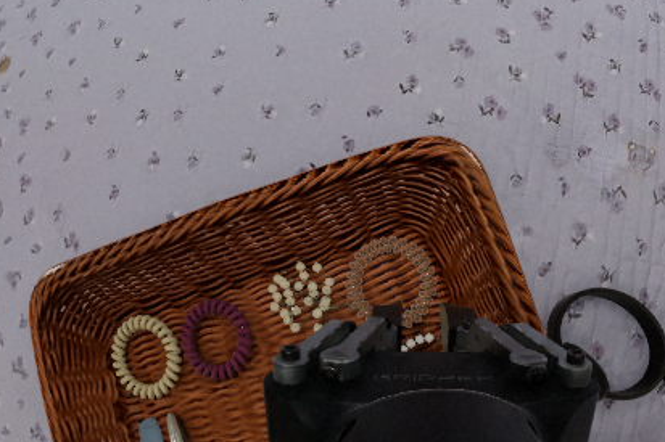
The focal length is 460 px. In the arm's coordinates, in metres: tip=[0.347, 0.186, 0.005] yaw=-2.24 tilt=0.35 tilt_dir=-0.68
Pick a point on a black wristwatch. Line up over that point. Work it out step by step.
Black wristwatch: pixel (659, 339)
Where the gripper would land: (417, 309)
Offset right in the image: about 0.150 m
Offset up in the image: about -0.020 m
Image right, in the arm's axes = (cos(yaw), sin(yaw)) = (cos(-2.24), sin(-2.24)) = (-0.620, -0.784)
Image up, in the arm's axes = (-sin(yaw), cos(yaw)) = (0.784, -0.620)
Move = offset right * image right + offset up * image up = 0.150 * (-0.620, -0.784) + (-0.020) * (0.784, -0.620) = (-0.109, -0.105) m
Target = tip + move = (0.347, 0.186) + (-0.109, -0.105) = (0.238, 0.081) m
Distance to move = sqrt((-0.109)^2 + (-0.105)^2) = 0.151 m
Lined up before moving (within 0.02 m)? 0.151 >= 0.02, so no
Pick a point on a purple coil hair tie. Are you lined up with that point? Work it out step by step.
Purple coil hair tie: pixel (205, 306)
Where the gripper would land: (417, 309)
Offset right in the image: about -0.132 m
Offset up in the image: about -0.005 m
Image right, in the arm's axes = (cos(yaw), sin(yaw)) = (cos(-2.24), sin(-2.24)) = (-0.620, -0.784)
Image up, in the arm's axes = (-sin(yaw), cos(yaw)) = (0.784, -0.620)
Move = offset right * image right + offset up * image up = -0.132 * (-0.620, -0.784) + (-0.005) * (0.784, -0.620) = (0.078, 0.107) m
Target = tip + move = (0.347, 0.186) + (0.078, 0.107) = (0.425, 0.293) m
Distance to move = sqrt(0.078^2 + 0.107^2) = 0.132 m
Lined up (within 0.02 m)? 0.132 >= 0.02, so no
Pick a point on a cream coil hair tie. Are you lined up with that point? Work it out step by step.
Cream coil hair tie: pixel (118, 354)
Where the gripper would land: (417, 309)
Offset right in the image: about -0.200 m
Offset up in the image: about -0.042 m
Image right, in the arm's axes = (cos(yaw), sin(yaw)) = (cos(-2.24), sin(-2.24)) = (-0.620, -0.784)
Image up, in the arm's axes = (-sin(yaw), cos(yaw)) = (0.784, -0.620)
Move = offset right * image right + offset up * image up = -0.200 * (-0.620, -0.784) + (-0.042) * (0.784, -0.620) = (0.091, 0.183) m
Target = tip + move = (0.347, 0.186) + (0.091, 0.183) = (0.438, 0.369) m
Distance to move = sqrt(0.091^2 + 0.183^2) = 0.204 m
Lined up (within 0.02 m)? 0.204 >= 0.02, so no
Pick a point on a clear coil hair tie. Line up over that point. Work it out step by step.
Clear coil hair tie: pixel (408, 320)
Where the gripper would land: (417, 309)
Offset right in the image: about -0.006 m
Offset up in the image: about -0.007 m
Image right, in the arm's axes = (cos(yaw), sin(yaw)) = (cos(-2.24), sin(-2.24)) = (-0.620, -0.784)
Image up, in the arm's axes = (-sin(yaw), cos(yaw)) = (0.784, -0.620)
Move = offset right * image right + offset up * image up = -0.006 * (-0.620, -0.784) + (-0.007) * (0.784, -0.620) = (-0.002, 0.009) m
Target = tip + move = (0.347, 0.186) + (-0.002, 0.009) = (0.345, 0.195) m
Distance to move = sqrt((-0.002)^2 + 0.009^2) = 0.009 m
Lined up before moving (within 0.02 m)? 0.009 < 0.02, so yes
